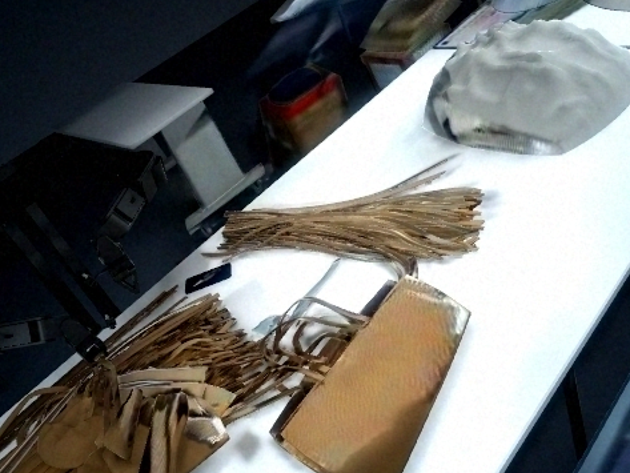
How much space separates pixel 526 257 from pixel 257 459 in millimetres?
870

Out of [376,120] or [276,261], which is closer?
[276,261]

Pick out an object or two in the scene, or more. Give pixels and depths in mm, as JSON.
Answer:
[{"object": "long brown strip", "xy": [60, 389], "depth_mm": 1826}, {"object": "white table", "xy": [177, 129], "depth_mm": 3575}]

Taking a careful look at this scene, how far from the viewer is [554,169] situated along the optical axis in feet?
6.32

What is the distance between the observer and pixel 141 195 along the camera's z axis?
1.91m

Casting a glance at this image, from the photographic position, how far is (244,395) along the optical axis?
1644 mm

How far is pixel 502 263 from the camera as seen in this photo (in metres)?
1.69

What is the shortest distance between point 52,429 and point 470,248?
1.21m

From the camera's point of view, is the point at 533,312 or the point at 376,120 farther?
the point at 376,120

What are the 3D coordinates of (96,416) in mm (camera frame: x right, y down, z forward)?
(-551, 454, 1602)

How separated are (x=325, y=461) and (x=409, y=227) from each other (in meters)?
0.80

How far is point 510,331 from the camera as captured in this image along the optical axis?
1498mm

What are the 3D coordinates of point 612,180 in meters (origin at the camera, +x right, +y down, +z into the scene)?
(0.866, -0.163, 1.791)

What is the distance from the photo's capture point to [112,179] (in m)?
2.07

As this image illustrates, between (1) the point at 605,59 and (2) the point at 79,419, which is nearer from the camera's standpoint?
(2) the point at 79,419

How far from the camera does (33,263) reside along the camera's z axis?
7.331 ft

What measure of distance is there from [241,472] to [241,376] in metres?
0.30

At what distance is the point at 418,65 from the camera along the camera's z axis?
2.90 m
